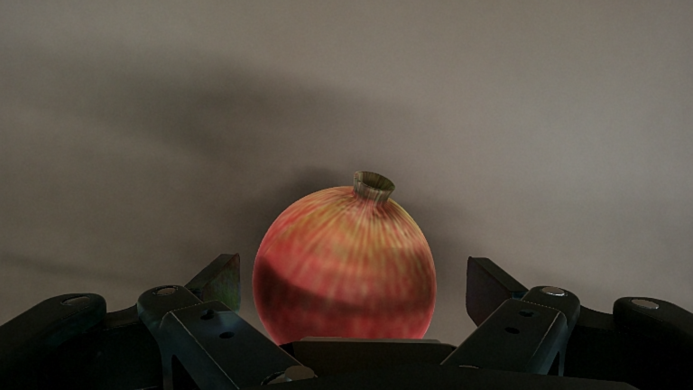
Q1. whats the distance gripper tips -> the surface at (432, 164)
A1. about 7.4 cm

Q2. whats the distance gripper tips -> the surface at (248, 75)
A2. about 11.1 cm

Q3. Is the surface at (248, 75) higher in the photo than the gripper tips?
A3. yes

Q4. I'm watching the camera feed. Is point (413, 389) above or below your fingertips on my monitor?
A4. below

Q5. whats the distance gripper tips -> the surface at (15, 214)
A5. about 18.3 cm

